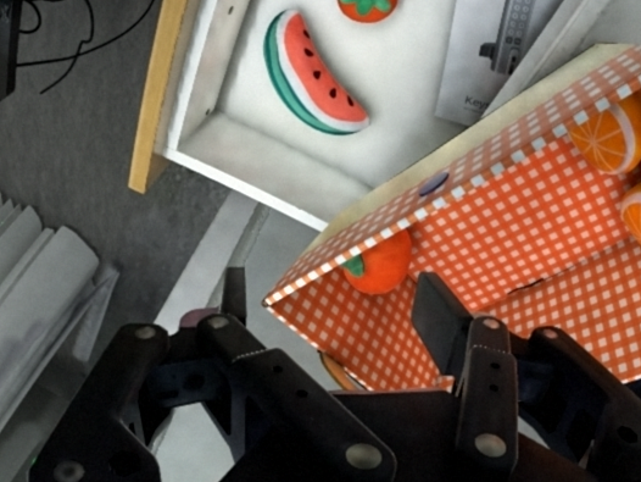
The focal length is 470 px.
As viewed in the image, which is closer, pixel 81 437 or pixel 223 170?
pixel 81 437

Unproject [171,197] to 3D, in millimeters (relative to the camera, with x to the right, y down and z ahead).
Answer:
(-525, -163, 1589)

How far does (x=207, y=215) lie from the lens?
1608mm

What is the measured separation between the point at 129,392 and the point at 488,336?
9.2cm

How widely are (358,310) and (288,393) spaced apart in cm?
24.5

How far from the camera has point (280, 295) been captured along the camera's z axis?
0.893 ft

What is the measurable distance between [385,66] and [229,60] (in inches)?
6.22

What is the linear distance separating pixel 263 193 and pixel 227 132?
0.09m

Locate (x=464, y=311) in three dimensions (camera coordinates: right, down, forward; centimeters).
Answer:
(4.5, 2.1, 13.9)

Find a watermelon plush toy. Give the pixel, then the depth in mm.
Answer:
(330, 110), 412 mm

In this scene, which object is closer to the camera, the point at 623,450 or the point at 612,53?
the point at 623,450

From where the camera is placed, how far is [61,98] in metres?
1.39

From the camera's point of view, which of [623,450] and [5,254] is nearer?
[623,450]

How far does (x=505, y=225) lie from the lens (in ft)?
1.03

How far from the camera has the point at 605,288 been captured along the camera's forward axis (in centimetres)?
28.7

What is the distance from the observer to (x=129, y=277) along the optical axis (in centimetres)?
196.7

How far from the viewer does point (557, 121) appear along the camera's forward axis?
6.70 inches

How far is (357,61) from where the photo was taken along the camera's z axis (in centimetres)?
42.7
